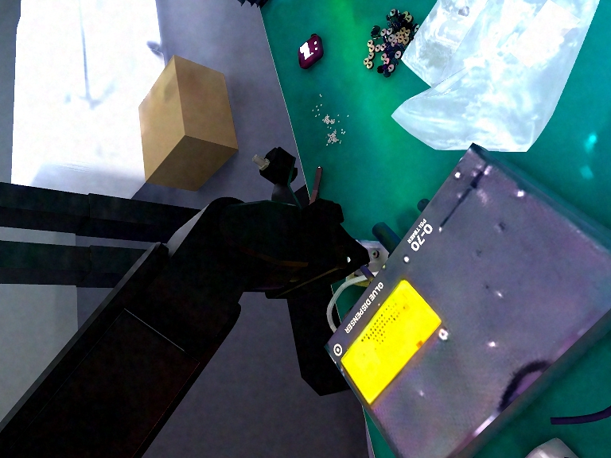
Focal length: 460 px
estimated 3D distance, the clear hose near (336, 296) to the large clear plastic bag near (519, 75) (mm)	285
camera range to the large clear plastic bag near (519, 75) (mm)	360
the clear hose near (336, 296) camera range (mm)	515
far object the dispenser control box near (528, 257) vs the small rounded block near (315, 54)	small rounded block
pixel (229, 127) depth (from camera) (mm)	2188
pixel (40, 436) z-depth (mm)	258
